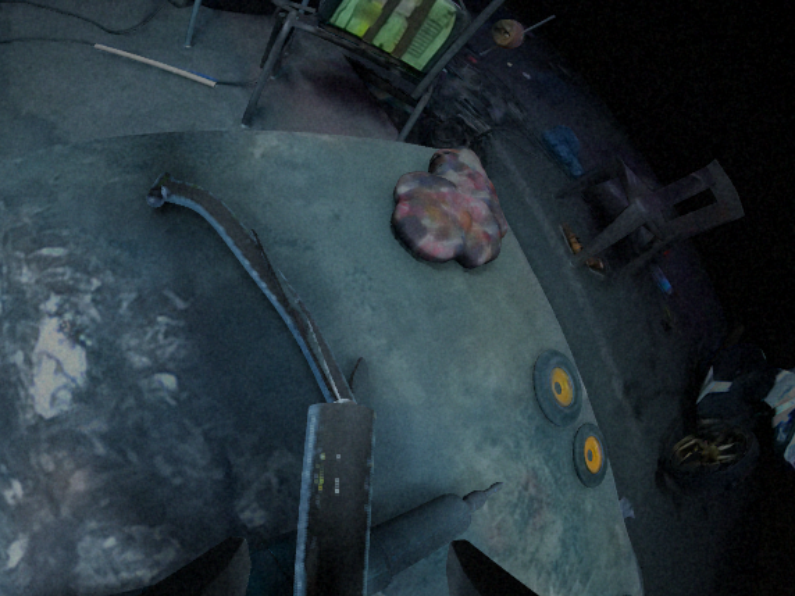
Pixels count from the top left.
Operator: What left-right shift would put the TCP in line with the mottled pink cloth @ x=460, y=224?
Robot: 10.1 cm to the right.
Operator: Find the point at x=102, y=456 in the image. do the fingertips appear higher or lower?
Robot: Lower.
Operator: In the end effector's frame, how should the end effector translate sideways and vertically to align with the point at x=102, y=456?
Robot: 16.1 cm to the left, 3.8 cm down.
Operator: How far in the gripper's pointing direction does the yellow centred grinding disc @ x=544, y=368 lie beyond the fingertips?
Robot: 33.2 cm.
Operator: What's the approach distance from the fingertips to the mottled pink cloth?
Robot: 31.6 cm.
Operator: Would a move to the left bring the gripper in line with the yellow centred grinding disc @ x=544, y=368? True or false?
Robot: False.
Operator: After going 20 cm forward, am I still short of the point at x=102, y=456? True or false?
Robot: False.
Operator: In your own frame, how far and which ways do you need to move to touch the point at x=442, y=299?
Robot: 8.2 cm to the right, 4.5 cm up, 31.3 cm forward.
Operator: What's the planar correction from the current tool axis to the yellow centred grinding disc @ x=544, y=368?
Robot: 21.0 cm to the right, 3.3 cm down.
